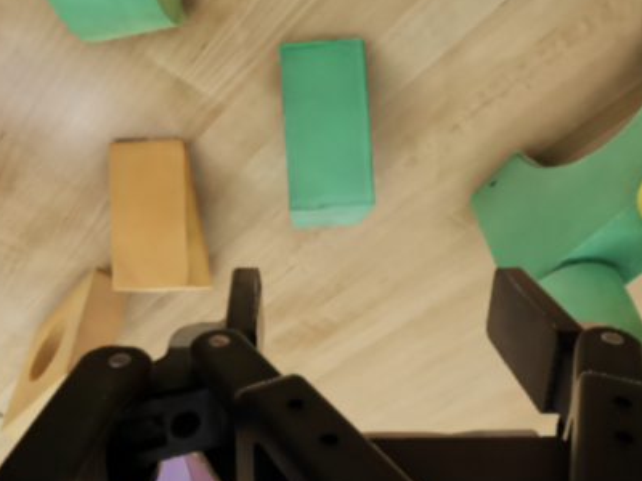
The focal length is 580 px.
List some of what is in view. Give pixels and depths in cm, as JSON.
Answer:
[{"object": "green triangle block", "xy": [334, 132], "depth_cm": 25.2}, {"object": "orange triangle block", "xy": [159, 215], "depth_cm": 27.6}]

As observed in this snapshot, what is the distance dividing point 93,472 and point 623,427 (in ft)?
0.26

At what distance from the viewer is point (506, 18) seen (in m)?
0.26

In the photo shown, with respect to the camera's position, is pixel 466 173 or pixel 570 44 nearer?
pixel 570 44

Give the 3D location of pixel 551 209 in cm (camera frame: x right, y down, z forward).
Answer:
(10.2, -1.4, 26.5)

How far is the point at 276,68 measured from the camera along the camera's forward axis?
263 mm

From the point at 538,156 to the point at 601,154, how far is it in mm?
54

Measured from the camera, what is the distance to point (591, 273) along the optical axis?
24.1cm

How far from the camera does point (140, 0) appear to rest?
0.668 ft

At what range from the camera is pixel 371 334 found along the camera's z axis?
1.280ft

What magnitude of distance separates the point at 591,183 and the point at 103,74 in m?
0.22

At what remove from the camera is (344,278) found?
1.160ft

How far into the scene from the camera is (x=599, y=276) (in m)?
0.24

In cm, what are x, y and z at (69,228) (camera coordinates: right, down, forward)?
(-13.8, -0.7, 31.2)

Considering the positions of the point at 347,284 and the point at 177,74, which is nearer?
the point at 177,74

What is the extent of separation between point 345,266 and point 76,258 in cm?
15.7

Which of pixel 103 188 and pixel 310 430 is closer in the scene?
pixel 310 430

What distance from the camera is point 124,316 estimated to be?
36.1cm
